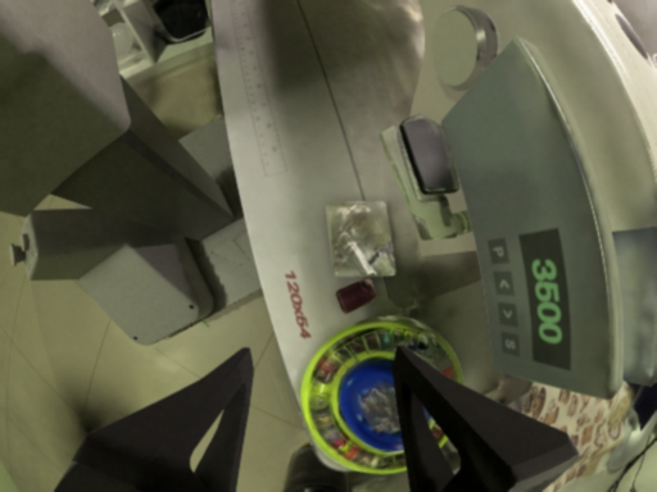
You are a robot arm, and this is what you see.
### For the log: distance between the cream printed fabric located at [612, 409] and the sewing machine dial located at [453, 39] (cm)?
roughly 42.5 cm

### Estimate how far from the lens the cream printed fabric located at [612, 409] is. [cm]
Maybe 18.8 cm.

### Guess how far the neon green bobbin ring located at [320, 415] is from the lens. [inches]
8.6 in from the camera.

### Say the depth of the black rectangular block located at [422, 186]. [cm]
The black rectangular block located at [422, 186] sits about 14.2 cm away.

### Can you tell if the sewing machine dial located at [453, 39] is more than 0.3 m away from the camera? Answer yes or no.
No

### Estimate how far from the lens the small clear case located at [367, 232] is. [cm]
It's roughly 24.5 cm from the lens.

